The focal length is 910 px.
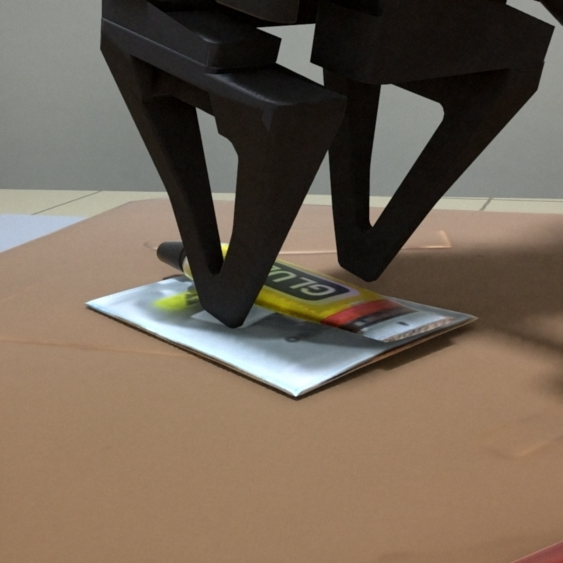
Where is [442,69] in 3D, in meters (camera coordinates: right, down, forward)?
(0.037, -0.049, 0.210)

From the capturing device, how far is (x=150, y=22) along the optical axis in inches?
8.01

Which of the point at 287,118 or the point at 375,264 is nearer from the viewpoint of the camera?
the point at 287,118

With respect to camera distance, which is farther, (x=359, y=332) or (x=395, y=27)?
(x=359, y=332)

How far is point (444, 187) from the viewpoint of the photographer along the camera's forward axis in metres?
0.25

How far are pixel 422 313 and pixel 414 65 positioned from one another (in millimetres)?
66

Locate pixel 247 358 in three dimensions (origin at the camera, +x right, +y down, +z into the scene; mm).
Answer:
(-8, 19, 223)

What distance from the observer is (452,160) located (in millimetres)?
245

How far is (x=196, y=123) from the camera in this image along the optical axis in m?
0.23

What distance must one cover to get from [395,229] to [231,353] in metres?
0.07

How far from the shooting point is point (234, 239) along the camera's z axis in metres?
0.22

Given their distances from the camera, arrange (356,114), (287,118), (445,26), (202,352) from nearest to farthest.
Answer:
(287,118)
(445,26)
(202,352)
(356,114)

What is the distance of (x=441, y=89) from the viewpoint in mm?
243

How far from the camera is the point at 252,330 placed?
240mm

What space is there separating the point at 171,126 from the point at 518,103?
0.09 m

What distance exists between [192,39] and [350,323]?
0.08m

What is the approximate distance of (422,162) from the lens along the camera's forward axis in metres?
0.25
